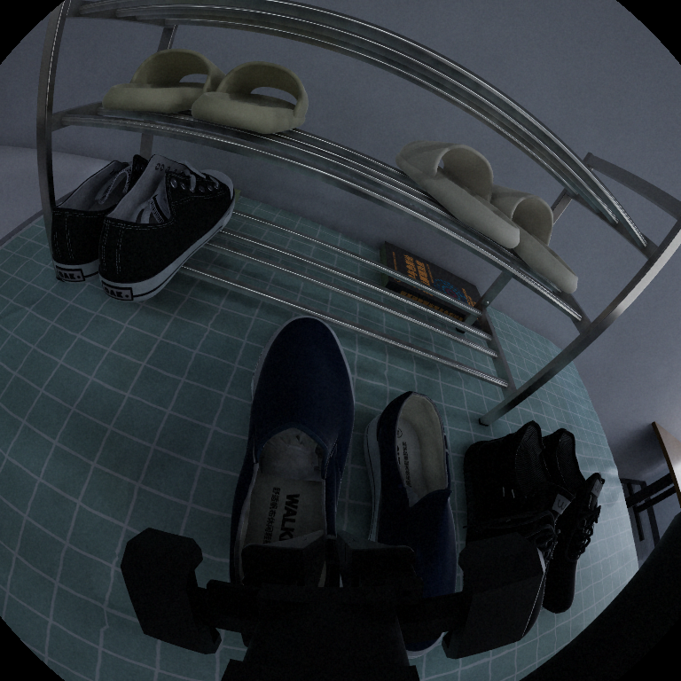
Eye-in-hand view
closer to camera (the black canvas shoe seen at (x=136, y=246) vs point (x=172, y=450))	The black canvas shoe seen at (x=136, y=246)
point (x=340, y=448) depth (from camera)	0.21 m
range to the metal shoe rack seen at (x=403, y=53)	0.17 m
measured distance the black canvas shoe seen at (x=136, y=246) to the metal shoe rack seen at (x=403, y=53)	0.28 m
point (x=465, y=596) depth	0.08 m
